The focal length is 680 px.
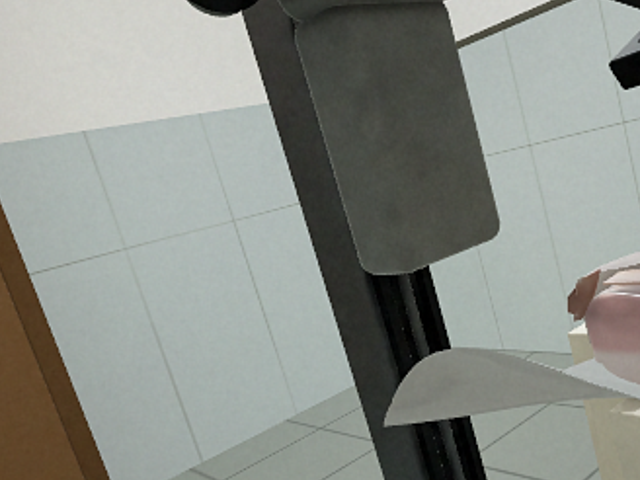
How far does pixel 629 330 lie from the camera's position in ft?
1.077

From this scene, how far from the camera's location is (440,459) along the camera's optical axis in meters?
0.859

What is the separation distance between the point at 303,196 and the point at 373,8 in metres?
0.268

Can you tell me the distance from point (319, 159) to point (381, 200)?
6.12 inches

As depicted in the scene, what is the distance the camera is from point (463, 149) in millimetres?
770

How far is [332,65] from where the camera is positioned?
2.361ft

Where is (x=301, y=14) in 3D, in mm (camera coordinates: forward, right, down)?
(735, -13, -229)

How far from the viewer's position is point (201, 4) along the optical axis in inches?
28.62

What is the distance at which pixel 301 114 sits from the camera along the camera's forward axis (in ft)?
2.800

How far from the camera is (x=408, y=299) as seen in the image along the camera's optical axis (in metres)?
0.857

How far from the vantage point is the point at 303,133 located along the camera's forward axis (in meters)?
0.862

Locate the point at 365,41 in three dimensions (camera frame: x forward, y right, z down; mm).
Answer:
(711, 50, -200)

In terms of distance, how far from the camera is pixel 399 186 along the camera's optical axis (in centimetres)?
71.7

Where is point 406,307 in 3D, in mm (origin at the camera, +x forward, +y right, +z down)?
(861, 112, 86)
